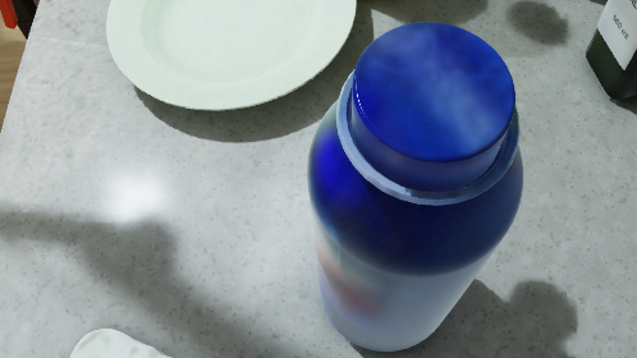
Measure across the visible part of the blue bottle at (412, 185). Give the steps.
Actual span ≈ 9.2 cm
Edge pixels: (308, 193), (522, 178)
Span in pixels = √((522 − 308)² + (193 − 178)²) = 215 px
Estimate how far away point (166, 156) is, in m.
0.529
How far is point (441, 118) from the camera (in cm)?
20.6
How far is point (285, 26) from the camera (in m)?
0.574
